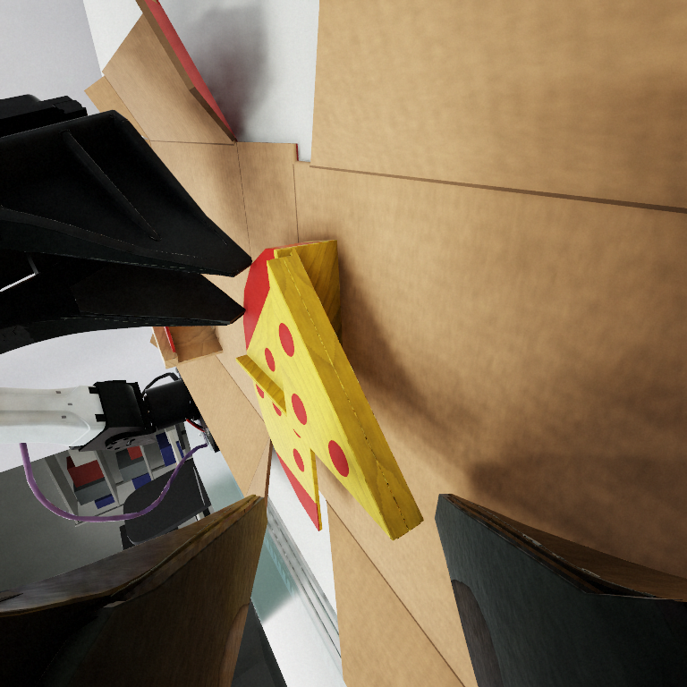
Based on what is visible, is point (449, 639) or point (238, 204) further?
point (238, 204)

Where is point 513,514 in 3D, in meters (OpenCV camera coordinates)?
(0.046, 0.046, 0.105)

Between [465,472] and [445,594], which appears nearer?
[465,472]

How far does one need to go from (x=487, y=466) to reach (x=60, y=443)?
1.718 ft

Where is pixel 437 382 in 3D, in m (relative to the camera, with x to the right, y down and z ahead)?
(0.028, 0.012, 0.117)

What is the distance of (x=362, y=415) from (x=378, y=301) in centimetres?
3.9

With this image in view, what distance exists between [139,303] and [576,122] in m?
0.177

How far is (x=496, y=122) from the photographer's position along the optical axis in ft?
0.240

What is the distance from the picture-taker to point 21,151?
13.5cm

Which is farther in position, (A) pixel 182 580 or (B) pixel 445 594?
(B) pixel 445 594

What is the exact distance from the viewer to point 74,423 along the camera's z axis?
448mm

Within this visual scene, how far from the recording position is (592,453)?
0.267ft

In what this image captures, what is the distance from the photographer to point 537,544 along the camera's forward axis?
6.3 centimetres

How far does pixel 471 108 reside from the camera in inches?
2.97

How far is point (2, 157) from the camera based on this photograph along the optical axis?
0.132m

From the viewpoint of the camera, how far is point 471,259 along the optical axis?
94 mm

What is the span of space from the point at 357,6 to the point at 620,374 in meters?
0.090
